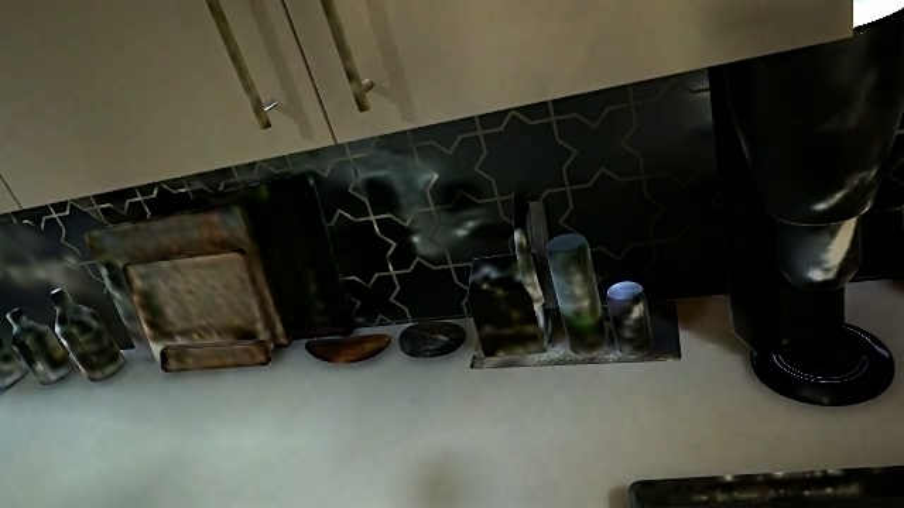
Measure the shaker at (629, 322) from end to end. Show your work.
Physical size ≈ 10.4 cm
Opposite edges: (623, 282), (635, 355)
Size in pixels = √((635 − 623)² + (355 − 282)²) = 74 px
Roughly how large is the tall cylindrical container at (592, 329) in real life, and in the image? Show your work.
Physical size ≈ 18.3 cm
Opposite edges: (564, 234), (589, 355)
Size in pixels = √((589 − 564)² + (355 − 234)²) = 124 px
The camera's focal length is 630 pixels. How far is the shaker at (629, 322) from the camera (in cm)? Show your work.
Depth = focal length × physical size / size in pixels = 630 × 10.4 / 74 = 88.5 cm
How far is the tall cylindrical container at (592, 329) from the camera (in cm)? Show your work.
Depth = focal length × physical size / size in pixels = 630 × 18.3 / 124 = 93.0 cm
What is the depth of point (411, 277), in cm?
107.2
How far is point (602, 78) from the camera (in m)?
0.511
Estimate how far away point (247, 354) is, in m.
1.131
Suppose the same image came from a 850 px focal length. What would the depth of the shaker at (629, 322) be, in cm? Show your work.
Depth = focal length × physical size / size in pixels = 850 × 10.4 / 74 = 119.5 cm
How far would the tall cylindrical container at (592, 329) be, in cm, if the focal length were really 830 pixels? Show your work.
Depth = focal length × physical size / size in pixels = 830 × 18.3 / 124 = 122.5 cm
